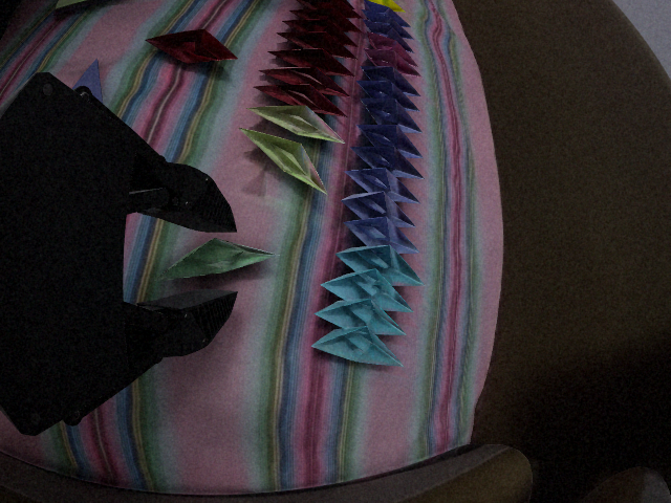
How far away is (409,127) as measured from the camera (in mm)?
298

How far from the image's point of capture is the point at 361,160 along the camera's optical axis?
276 millimetres

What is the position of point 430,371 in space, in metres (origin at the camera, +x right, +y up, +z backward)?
(0.101, -0.128, -0.282)

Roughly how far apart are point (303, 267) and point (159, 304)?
128 mm

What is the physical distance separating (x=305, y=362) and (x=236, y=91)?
9.55 inches

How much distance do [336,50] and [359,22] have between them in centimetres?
10.8

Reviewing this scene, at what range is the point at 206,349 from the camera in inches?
7.40

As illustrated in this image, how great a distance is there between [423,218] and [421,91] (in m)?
0.19

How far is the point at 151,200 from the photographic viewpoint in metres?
0.10

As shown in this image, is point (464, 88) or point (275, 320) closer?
point (275, 320)

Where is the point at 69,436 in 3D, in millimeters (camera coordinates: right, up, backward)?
(-196, -136, -119)

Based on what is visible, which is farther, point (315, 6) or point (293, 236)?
point (315, 6)

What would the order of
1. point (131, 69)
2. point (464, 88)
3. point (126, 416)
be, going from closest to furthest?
point (126, 416) < point (131, 69) < point (464, 88)

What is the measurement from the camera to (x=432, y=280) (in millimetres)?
296

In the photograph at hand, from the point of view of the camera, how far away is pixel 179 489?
0.501 feet

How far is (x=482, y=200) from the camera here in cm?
37.6

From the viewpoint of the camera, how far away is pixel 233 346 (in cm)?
19.8
